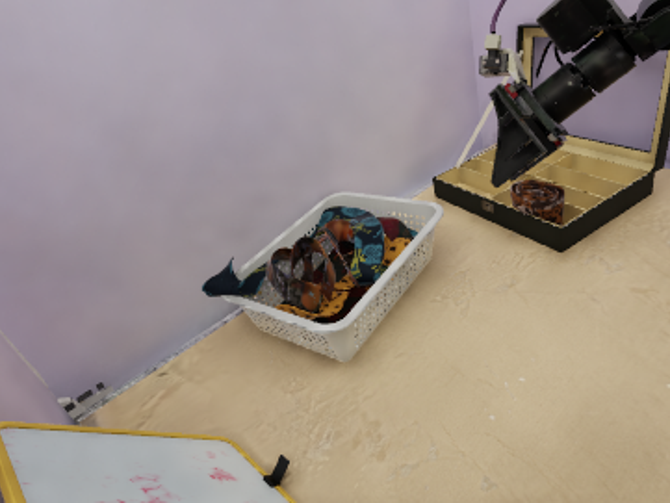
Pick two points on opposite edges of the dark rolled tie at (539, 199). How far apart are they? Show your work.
Actual size ≈ 10.4 cm
Edge pixels: (510, 189), (563, 207)
Apparent size = sqrt((563 - 510)^2 + (207 - 189)^2) = 56 px
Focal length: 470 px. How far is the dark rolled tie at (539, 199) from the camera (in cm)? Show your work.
Depth = focal length * actual size / apparent size = 470 * 10.4 / 56 = 87.3 cm
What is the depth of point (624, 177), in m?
0.91
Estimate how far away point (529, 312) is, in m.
0.71
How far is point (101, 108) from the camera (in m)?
0.67
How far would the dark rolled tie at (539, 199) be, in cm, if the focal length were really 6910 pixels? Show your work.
Depth = focal length * actual size / apparent size = 6910 * 10.4 / 56 = 1283.3 cm
